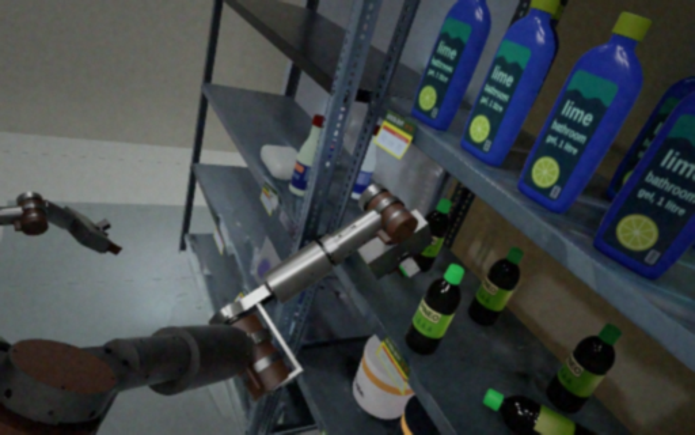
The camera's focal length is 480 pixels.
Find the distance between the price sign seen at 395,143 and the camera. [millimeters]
Approximately 909 millimeters

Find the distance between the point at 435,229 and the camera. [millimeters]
Approximately 1138 millimeters

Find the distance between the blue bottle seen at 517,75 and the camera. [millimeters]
Approximately 737 millimeters

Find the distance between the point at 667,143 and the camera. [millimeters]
Approximately 541 millimeters

